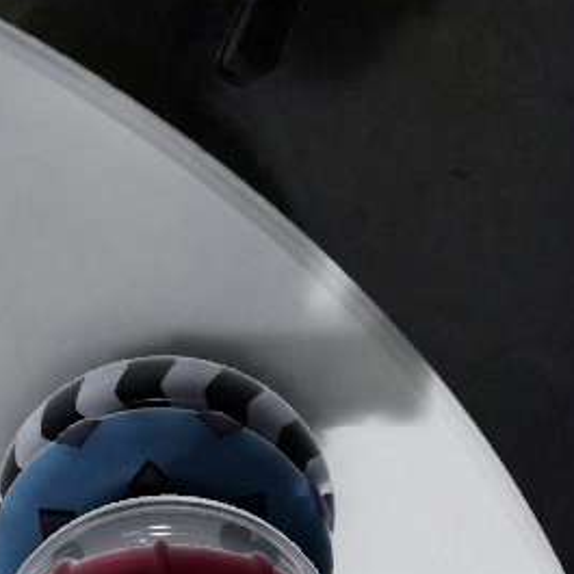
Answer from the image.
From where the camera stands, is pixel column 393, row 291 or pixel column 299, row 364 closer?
Pixel column 299, row 364
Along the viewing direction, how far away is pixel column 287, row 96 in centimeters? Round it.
127 cm
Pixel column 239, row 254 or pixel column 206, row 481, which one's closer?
Pixel column 206, row 481
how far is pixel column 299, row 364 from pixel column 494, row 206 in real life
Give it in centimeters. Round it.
118 cm
